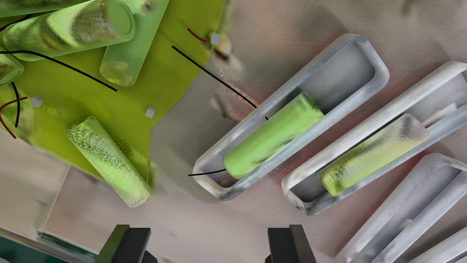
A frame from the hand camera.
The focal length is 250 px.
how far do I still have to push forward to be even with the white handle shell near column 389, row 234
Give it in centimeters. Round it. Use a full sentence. Measured along the approach axis, the fingertips are short of the white handle shell near column 389, row 234 by 5 cm.
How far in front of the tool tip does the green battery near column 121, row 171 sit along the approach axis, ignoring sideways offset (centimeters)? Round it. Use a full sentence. The forward offset of the green battery near column 121, row 171 from the gripper's fingertips along the gripper's axis is 4 cm.
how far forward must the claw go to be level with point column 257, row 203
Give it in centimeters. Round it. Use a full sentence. Along where the gripper points, the separation between its tips and point column 257, row 203 is 6 cm.
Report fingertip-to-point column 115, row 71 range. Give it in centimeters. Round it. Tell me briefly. Distance from the fingertips to point column 115, row 71: 8 cm.
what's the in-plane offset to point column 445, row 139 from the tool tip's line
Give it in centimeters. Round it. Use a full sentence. To point right at point column 445, row 139, I need to shift 12 cm right and 1 cm up.
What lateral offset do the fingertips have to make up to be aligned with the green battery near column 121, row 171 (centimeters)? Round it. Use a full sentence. The lateral offset of the green battery near column 121, row 171 from the gripper fingertips is 5 cm left.
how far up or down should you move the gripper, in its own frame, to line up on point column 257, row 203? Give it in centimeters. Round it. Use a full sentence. The up/down offset of point column 257, row 203 from the tool axis, in the tool frame, is 3 cm down.
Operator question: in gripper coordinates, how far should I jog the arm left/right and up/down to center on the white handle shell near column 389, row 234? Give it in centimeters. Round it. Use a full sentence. The sideways and vertical offset from the gripper's axis to the white handle shell near column 389, row 234 is 11 cm right and 6 cm down.
